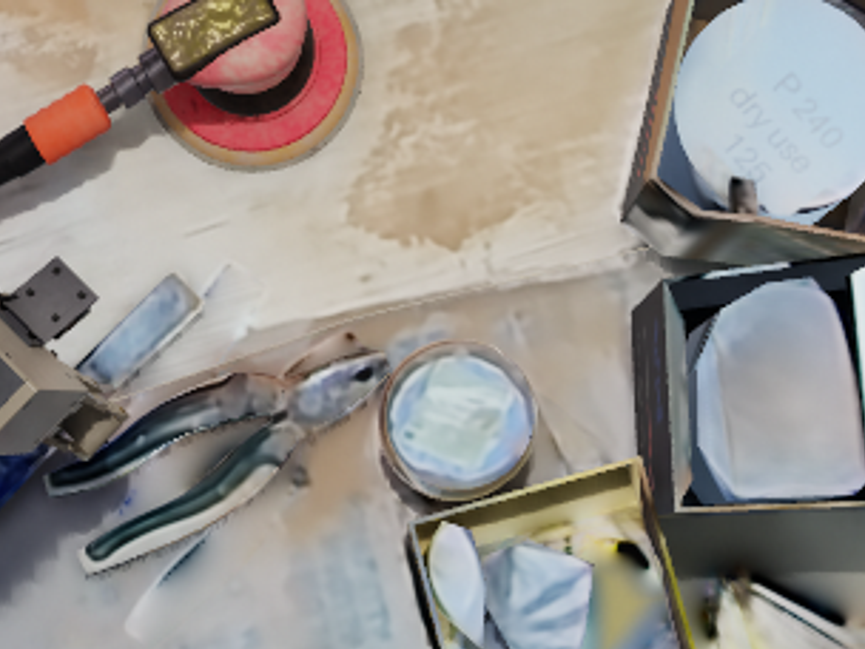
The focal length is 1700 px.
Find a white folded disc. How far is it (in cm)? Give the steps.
Pixel: (453, 565)
Edge pixels: (441, 521), (471, 639)
Span in the image = √((471 − 441)² + (639 − 521)²) = 122 px
True span ≈ 6.5 cm
Distance from the camera = focal length × true span / span in the image = 1700 × 6.5 / 122 = 90.6 cm
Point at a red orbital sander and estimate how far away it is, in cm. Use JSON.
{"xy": [283, 86], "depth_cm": 91.5}
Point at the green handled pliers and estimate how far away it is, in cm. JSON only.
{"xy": [300, 419], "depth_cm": 94.6}
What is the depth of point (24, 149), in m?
0.879
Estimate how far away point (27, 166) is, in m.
0.885
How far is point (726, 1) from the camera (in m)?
0.923
